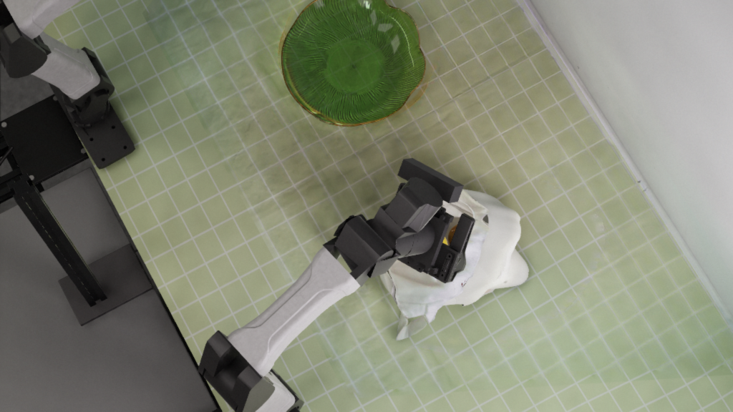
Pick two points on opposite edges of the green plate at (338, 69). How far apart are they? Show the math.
Physical size ≈ 23.2 cm
Opposite edges: (281, 63), (425, 63)
Size in the image = 425 - 281 = 144 px
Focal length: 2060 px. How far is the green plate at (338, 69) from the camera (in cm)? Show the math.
Depth = focal length × physical size / size in the image = 2060 × 23.2 / 144 = 331.9 cm
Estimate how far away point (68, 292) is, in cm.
328.3
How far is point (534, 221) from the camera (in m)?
3.258
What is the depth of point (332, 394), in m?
3.191
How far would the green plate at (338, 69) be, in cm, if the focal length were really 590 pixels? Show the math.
Depth = focal length × physical size / size in the image = 590 × 23.2 / 144 = 95.1 cm
